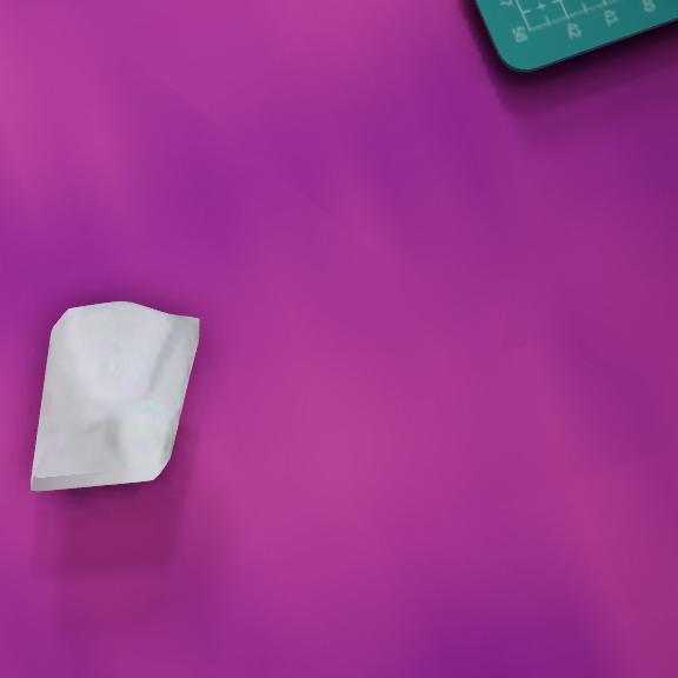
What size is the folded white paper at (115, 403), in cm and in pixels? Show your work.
Actual span ≈ 4.3 cm
Edges: (104, 484), (129, 302)
Apparent span = √((129 − 104)² + (484 − 302)²) = 184 px
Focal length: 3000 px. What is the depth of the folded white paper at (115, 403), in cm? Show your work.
Distance = focal length × actual span ÷ apparent span = 3000 × 4.3 ÷ 184 = 70.1 cm
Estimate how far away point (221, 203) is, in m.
0.729
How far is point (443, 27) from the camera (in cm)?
74.2
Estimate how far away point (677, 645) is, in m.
0.698
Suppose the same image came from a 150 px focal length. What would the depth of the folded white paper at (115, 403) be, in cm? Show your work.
Distance = focal length × actual span ÷ apparent span = 150 × 4.3 ÷ 184 = 3.5 cm
